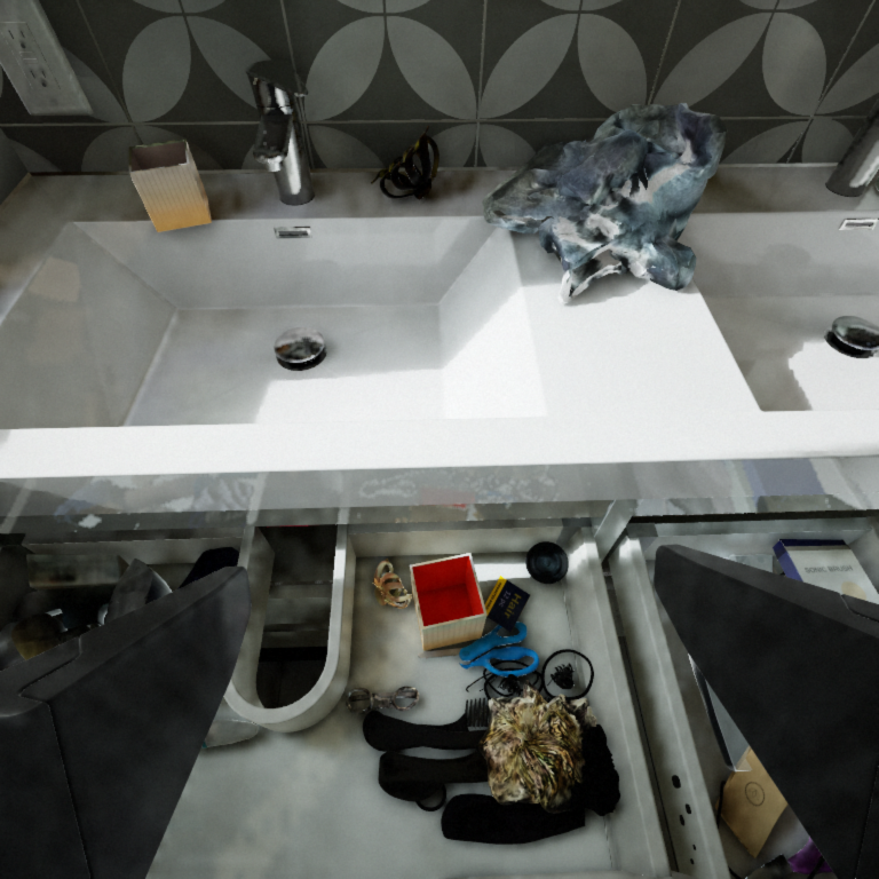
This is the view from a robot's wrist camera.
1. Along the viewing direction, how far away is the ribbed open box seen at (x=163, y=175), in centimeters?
59.2 centimeters
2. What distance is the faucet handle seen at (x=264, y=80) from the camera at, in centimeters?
54.2 centimeters
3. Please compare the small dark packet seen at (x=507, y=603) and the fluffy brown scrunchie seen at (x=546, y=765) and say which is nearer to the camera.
The fluffy brown scrunchie
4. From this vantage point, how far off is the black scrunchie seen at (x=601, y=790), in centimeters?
49.2 centimeters
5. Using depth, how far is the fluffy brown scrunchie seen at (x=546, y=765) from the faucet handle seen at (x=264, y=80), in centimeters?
74.7 centimeters
